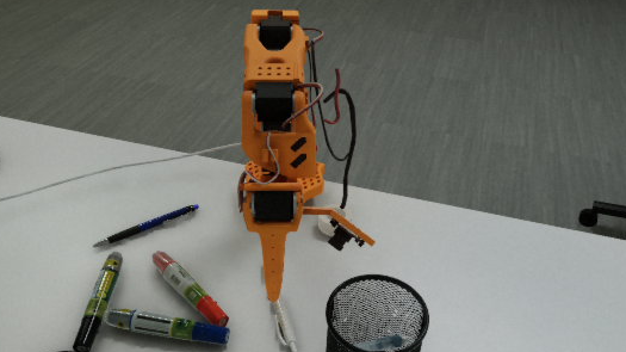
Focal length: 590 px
The red-capped marker seen at [178, 277] lies at roughly 26 in from the camera.
Measured point to point, the blue-capped marker seen at [161, 327] and the black-capped marker seen at [106, 282] are 4 in apart.
Depth-wise, of point [277, 338] and point [196, 134], the nearer is point [277, 338].
Between the black-capped marker seen at [106, 282] and point [570, 189], the object deeper in the scene is point [570, 189].
